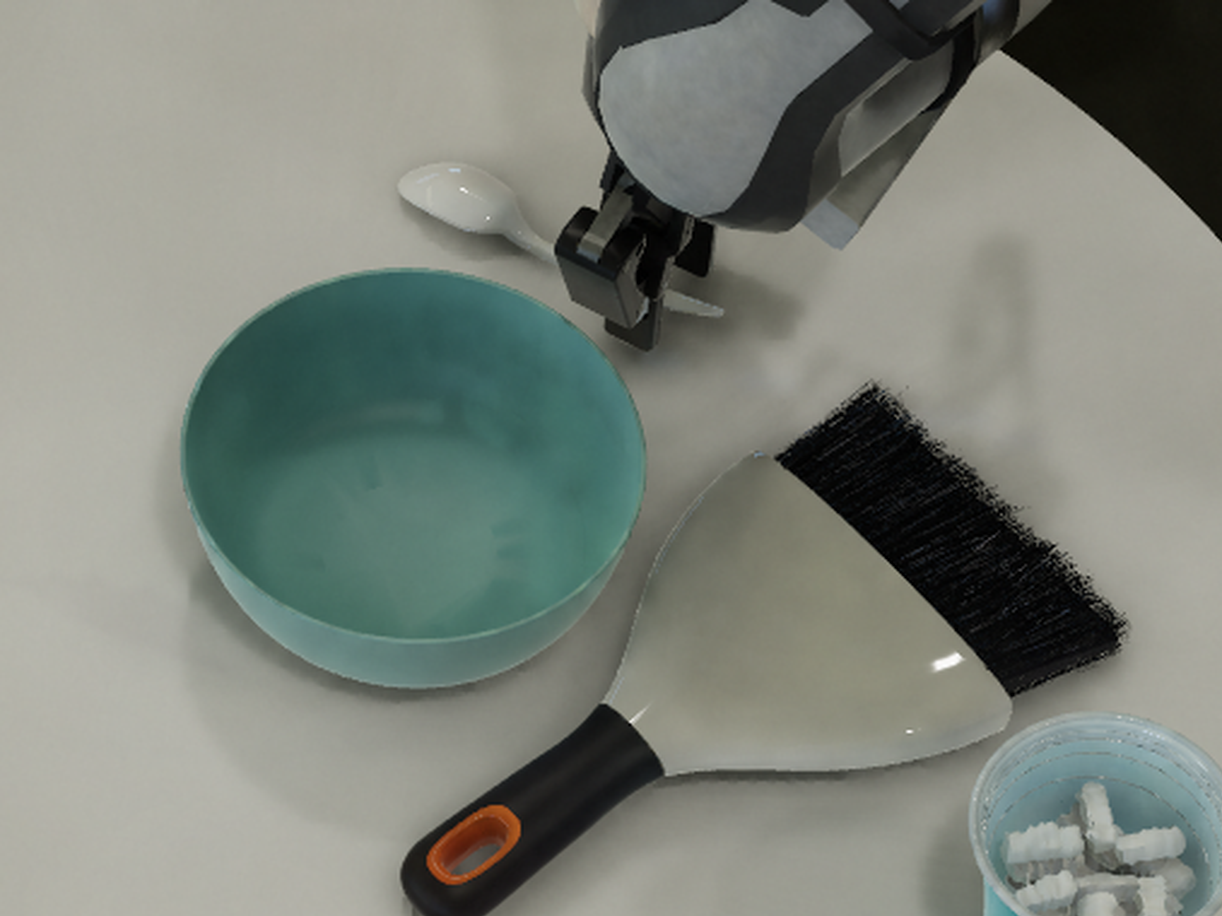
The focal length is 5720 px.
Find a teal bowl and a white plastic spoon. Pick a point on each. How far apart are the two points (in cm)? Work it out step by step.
Teal bowl: at (420, 468), depth ≈ 217.1 cm
White plastic spoon: at (480, 210), depth ≈ 222.5 cm
Difference across the image ≈ 10.6 cm
Depth difference = 222.5 - 217.1 = 5.4 cm
Total distance = √(difference across the image² + depth difference²) = √(10.6² + 5.4²) = 11.9 cm
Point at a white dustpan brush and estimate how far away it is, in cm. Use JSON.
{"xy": [859, 611], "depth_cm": 211.7}
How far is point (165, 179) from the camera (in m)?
2.242
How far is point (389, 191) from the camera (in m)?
2.247
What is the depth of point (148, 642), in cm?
212.7
